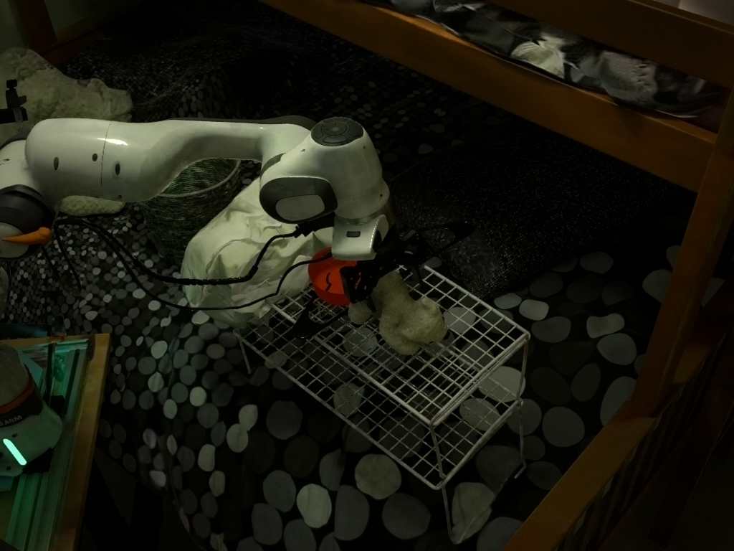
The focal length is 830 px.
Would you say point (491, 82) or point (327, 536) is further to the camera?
point (327, 536)

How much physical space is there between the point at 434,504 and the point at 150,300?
84.3cm

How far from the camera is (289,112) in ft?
8.09

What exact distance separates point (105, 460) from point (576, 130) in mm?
1885

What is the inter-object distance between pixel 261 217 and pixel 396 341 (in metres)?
0.37

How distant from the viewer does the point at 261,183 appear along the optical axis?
117.3 cm

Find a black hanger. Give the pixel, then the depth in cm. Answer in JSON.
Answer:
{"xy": [310, 328], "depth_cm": 141.3}

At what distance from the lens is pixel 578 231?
195.5 centimetres

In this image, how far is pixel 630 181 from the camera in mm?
2026

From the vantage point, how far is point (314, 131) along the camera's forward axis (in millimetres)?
1138

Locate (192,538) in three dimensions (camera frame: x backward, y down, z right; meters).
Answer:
(-1.766, 0.558, -0.370)

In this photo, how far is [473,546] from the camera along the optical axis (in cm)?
149.2

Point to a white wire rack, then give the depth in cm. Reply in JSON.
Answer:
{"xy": [236, 333], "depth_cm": 168.3}

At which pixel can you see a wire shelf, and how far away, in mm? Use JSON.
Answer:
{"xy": [451, 405], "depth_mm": 1291}

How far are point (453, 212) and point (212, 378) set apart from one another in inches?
26.93

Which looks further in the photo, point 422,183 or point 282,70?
point 282,70

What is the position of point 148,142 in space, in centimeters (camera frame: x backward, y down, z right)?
(-113.5, -18.1, -29.8)

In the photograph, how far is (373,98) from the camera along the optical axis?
2.53 metres

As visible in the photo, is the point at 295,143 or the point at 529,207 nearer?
the point at 295,143

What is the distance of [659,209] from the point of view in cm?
206.7
